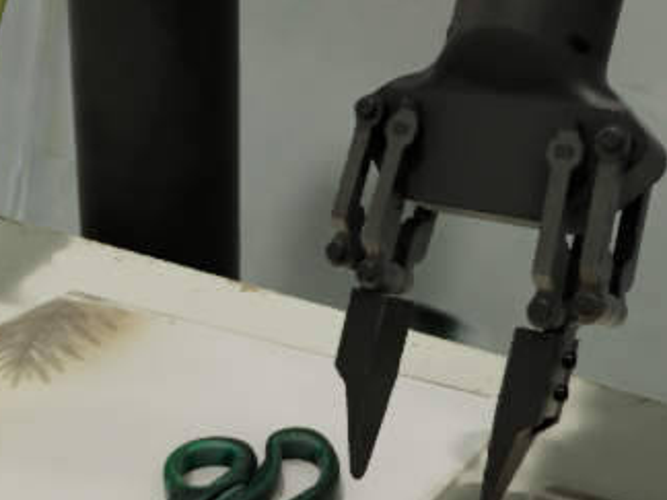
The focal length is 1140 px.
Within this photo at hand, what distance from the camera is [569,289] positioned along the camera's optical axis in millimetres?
349

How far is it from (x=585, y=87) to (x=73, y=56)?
1.900ft

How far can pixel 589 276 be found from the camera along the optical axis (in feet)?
1.063

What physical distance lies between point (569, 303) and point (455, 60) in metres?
0.080

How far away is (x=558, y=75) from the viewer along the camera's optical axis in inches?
13.31

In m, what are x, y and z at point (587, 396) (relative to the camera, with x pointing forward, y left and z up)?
(0.569, -0.124, -0.072)

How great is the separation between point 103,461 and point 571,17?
0.274m

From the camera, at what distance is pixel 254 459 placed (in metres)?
0.468

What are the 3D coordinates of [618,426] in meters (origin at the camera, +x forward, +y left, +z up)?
(0.539, -0.132, -0.083)

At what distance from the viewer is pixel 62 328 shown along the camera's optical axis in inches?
24.51

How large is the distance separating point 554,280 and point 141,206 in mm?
558

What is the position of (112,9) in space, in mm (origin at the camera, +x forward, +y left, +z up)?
(803, 155, 168)

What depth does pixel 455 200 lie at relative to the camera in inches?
13.82

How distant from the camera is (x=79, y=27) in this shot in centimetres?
82.5

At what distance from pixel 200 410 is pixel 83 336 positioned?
0.111 m

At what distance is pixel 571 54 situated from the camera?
1.108ft

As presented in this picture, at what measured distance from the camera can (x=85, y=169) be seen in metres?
0.862
